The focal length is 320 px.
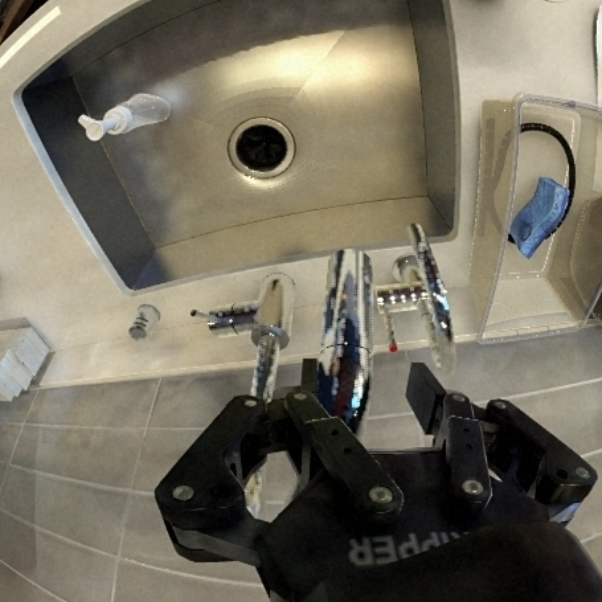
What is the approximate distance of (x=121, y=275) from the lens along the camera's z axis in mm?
520

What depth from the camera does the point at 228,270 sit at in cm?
49.7

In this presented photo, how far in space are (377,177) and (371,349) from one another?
0.467 meters

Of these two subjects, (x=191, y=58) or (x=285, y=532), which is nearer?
(x=285, y=532)

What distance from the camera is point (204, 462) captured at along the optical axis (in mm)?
78

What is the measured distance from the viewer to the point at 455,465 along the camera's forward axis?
0.072 metres

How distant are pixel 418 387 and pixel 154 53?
0.591 m

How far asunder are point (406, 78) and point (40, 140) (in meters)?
0.562

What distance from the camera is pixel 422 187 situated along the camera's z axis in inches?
21.26

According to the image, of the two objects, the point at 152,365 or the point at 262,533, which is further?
the point at 152,365

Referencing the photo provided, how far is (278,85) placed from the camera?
439 millimetres

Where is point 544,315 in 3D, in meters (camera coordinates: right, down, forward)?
(0.376, 0.008, 0.400)

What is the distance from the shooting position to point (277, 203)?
1.909 feet

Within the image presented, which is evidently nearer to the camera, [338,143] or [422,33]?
[422,33]

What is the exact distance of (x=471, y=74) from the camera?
0.273m

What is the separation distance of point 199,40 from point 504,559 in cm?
60.1

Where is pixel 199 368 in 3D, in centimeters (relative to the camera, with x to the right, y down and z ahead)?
(-16.1, 10.4, 48.2)
